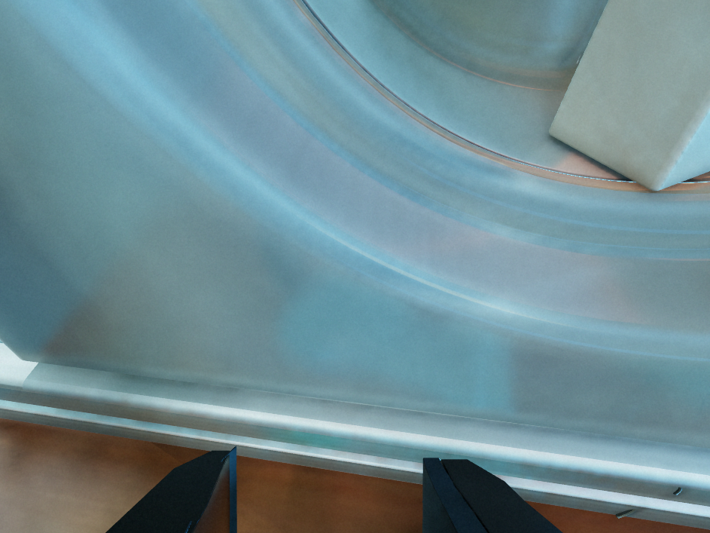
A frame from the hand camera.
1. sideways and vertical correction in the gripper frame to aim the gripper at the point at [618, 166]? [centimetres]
right: 7.6 and up: 7.7
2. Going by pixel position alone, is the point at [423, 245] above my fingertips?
yes
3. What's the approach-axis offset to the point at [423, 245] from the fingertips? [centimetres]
0.7
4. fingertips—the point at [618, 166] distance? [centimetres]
11.1
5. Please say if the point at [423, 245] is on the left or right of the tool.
right
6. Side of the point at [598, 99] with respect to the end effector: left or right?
right
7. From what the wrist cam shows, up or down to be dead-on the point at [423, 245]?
up
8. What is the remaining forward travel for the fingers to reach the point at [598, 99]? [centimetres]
2.2
